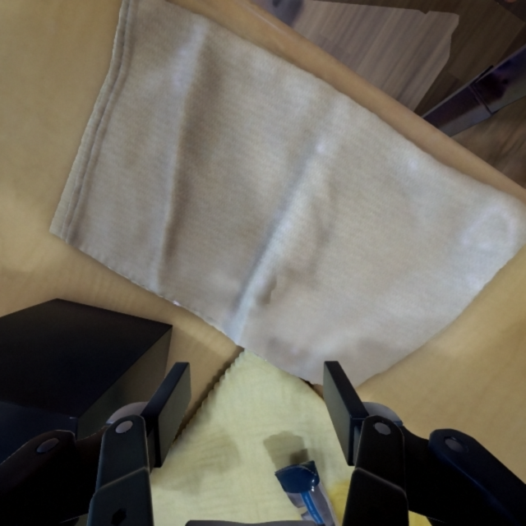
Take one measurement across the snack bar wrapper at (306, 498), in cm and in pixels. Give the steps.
Real size ≈ 3.4 cm
Edge pixels: (292, 504), (325, 491)
Apparent size = sqrt((325 - 292)^2 + (504 - 491)^2) = 35 px
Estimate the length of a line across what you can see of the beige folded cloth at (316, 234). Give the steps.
Real size ≈ 34.3 cm
Edge pixels: (96, 102), (457, 318)
Apparent size = sqrt((457 - 96)^2 + (318 - 102)^2) = 421 px
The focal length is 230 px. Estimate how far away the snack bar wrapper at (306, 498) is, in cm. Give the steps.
Distance from the camera = focal length * real size / apparent size = 230 * 3.4 / 35 = 22.3 cm
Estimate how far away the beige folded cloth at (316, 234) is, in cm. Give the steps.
Distance from the camera = focal length * real size / apparent size = 230 * 34.3 / 421 = 18.7 cm
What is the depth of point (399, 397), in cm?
22.2
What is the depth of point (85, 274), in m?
0.219
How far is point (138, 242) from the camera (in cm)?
19.9
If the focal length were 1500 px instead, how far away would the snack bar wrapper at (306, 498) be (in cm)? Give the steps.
Distance from the camera = focal length * real size / apparent size = 1500 * 3.4 / 35 = 145.7 cm
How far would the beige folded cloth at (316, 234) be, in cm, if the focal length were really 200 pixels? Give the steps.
Distance from the camera = focal length * real size / apparent size = 200 * 34.3 / 421 = 16.3 cm
